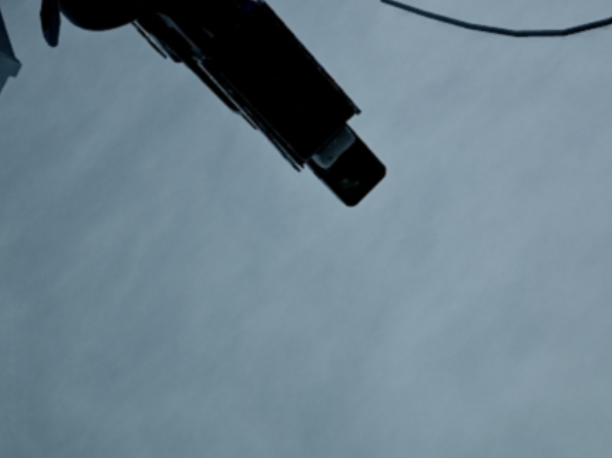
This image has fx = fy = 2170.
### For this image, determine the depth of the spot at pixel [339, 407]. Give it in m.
About 2.46 m.

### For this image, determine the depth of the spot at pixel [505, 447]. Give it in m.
About 2.21 m.

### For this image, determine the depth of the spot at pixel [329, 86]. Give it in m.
About 0.79 m.

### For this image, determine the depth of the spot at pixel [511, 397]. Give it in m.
About 2.25 m.

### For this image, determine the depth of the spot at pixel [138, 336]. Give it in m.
About 2.87 m.

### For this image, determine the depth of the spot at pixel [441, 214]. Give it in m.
About 2.55 m.

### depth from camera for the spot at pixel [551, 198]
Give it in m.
About 2.42 m.

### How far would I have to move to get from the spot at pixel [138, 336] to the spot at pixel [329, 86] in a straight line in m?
About 2.10 m.

